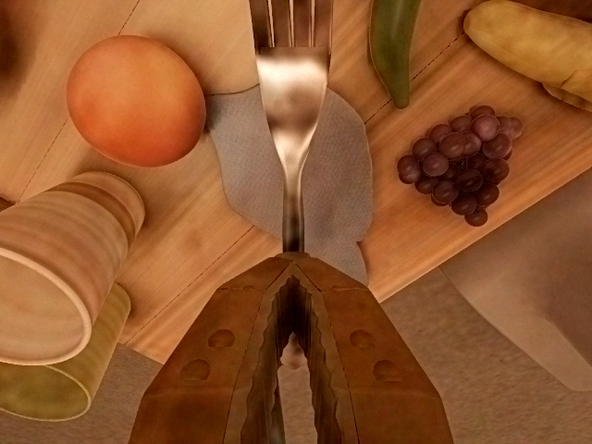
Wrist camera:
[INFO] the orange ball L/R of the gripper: Left
